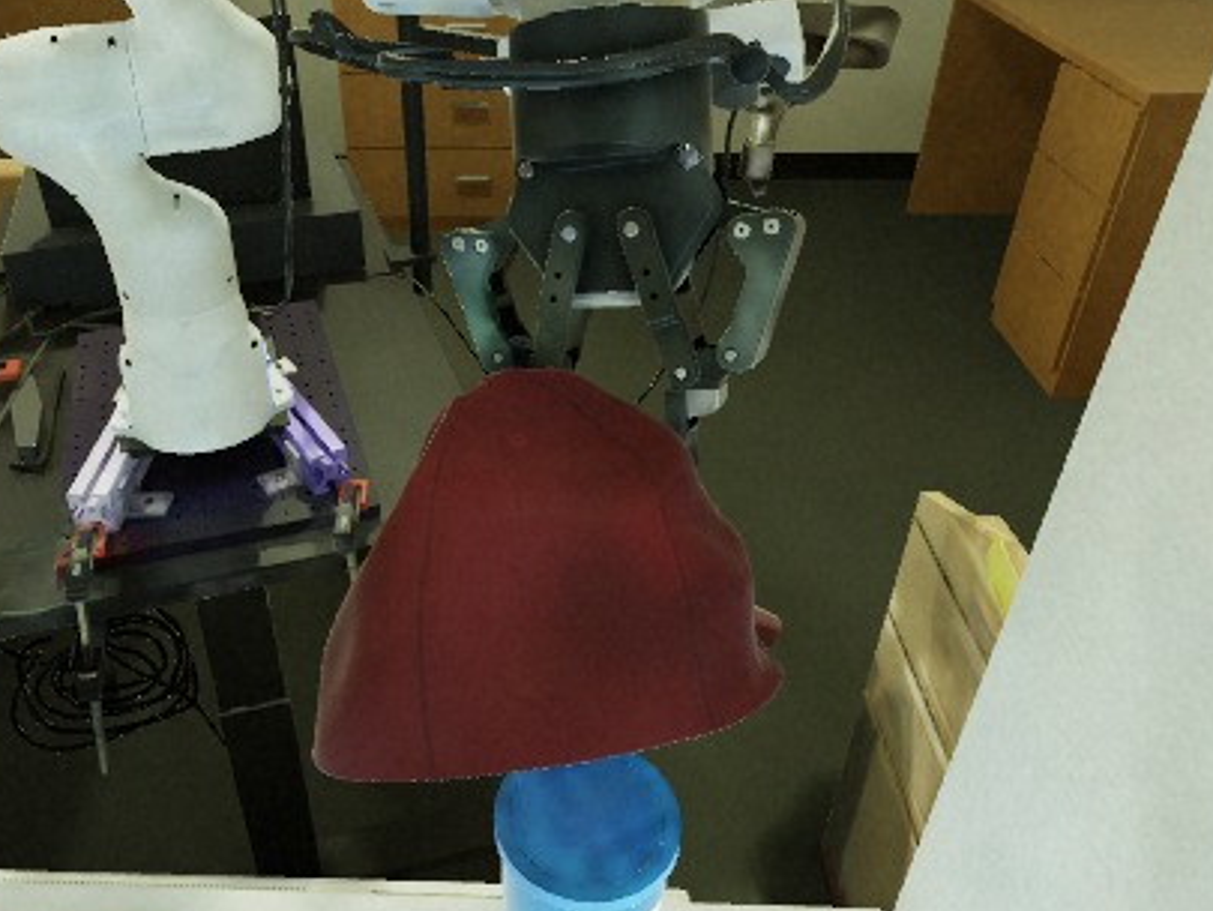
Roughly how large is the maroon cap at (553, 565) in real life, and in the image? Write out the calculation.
Real size ≈ 13.6 cm
Edge pixels: (348, 590), (742, 543)
Size in the image = √((742 − 348)² + (590 − 543)²) = 397 px
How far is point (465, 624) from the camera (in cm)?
30.2
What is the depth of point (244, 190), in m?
1.432
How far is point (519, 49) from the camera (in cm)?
36.1
